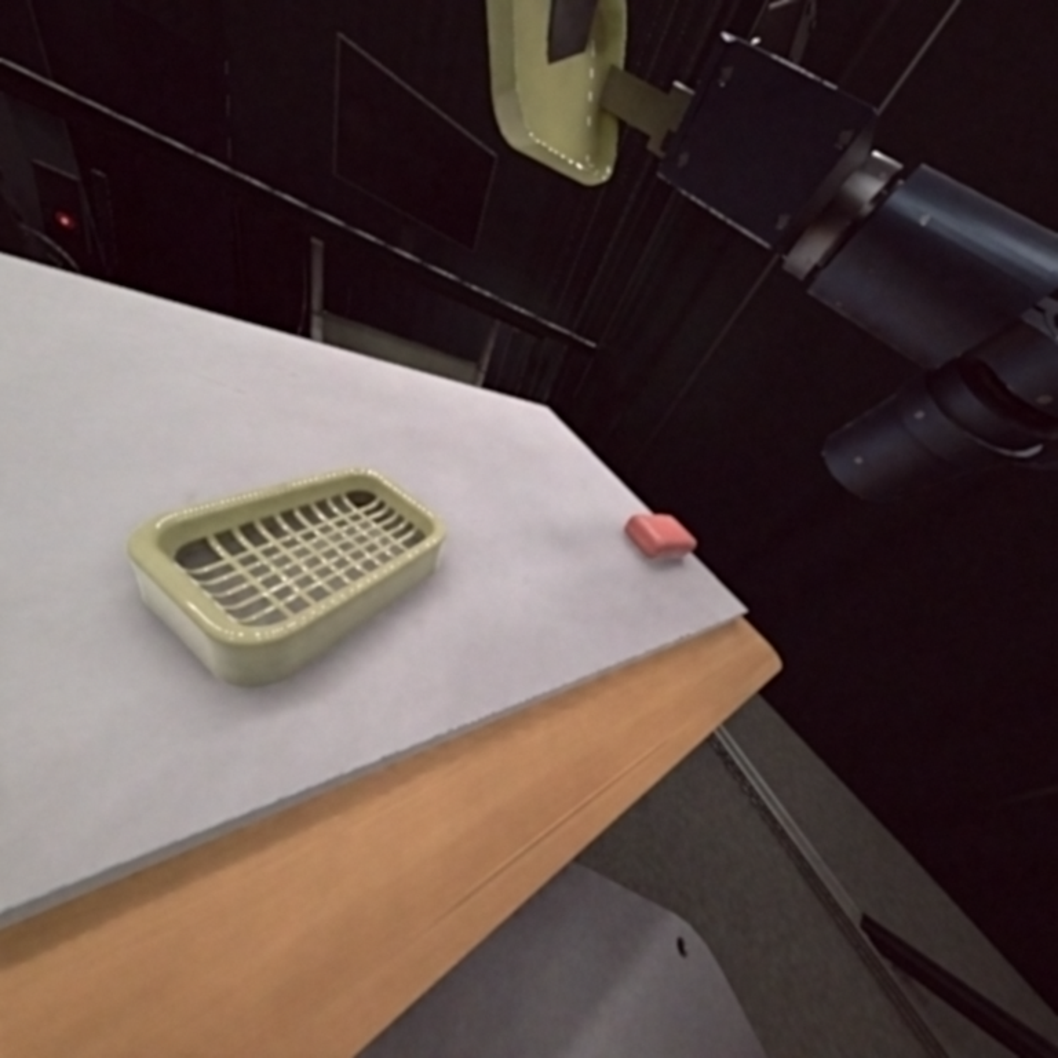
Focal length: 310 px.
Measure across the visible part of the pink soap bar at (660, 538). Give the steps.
Physical size ≈ 7.6 cm
Edge pixels: (635, 513), (679, 557)
Size in the image = √((679 − 635)² + (557 − 513)²) = 62 px
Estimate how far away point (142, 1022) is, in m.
0.085
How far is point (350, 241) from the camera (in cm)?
83.2
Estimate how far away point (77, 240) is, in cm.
102.4
